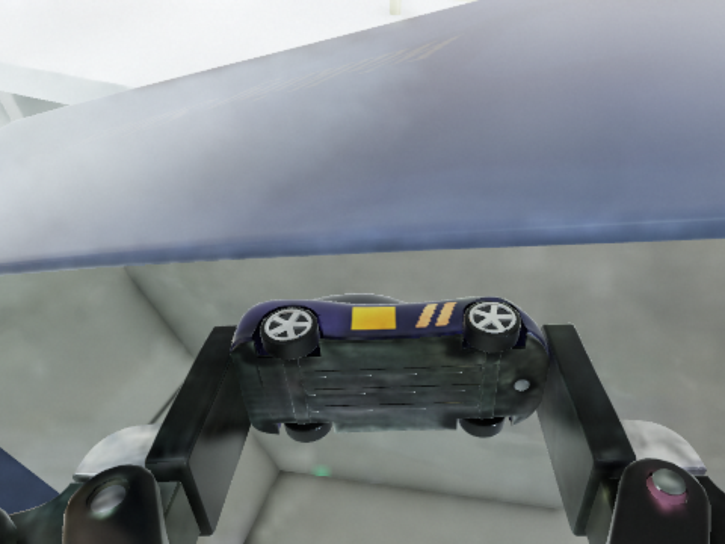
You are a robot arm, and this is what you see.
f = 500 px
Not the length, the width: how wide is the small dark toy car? Approximately 0.031 meters.
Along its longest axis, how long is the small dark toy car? Approximately 0.065 meters.
